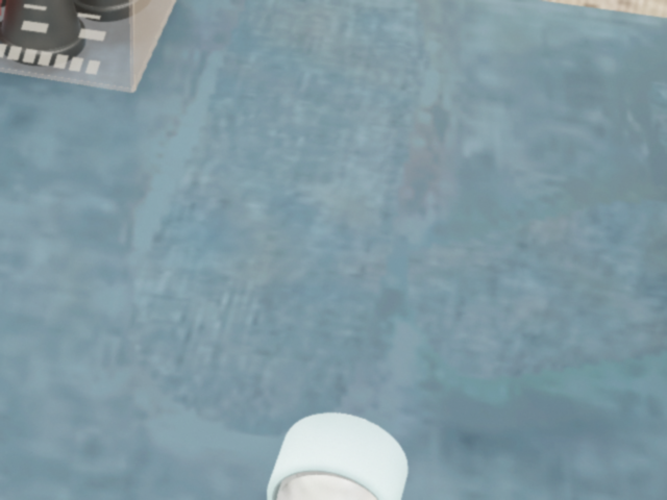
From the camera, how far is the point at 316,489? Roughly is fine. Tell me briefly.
Somewhere near 0.31 m.
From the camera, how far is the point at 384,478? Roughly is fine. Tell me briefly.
Somewhere near 0.31 m.
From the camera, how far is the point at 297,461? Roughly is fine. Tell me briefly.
Somewhere near 0.31 m.
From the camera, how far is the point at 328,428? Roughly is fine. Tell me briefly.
Somewhere near 0.32 m.
